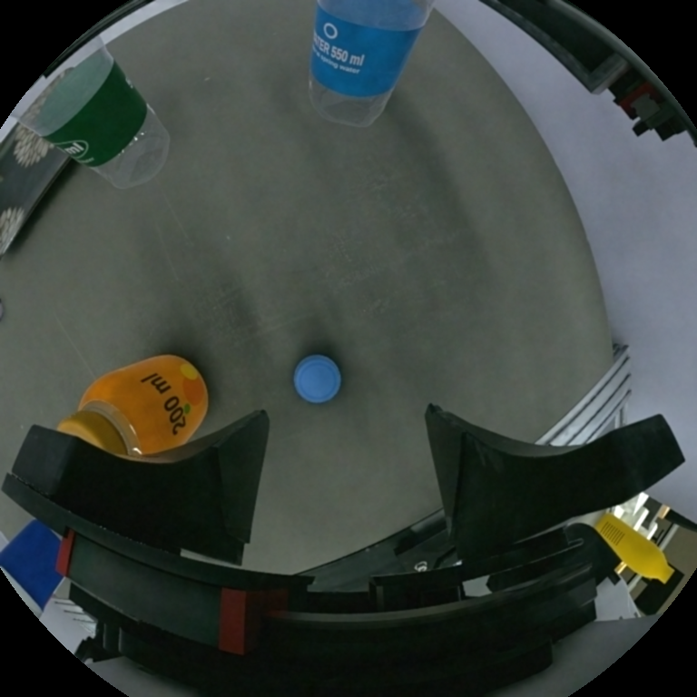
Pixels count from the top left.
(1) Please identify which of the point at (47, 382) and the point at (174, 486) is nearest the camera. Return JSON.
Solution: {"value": "point at (174, 486)"}
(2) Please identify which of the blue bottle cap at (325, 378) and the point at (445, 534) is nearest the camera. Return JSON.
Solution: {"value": "blue bottle cap at (325, 378)"}
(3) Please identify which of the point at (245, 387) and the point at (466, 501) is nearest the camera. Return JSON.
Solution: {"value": "point at (466, 501)"}
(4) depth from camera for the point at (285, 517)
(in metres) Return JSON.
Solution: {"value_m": 0.220}
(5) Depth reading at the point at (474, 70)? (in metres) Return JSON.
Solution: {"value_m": 0.188}
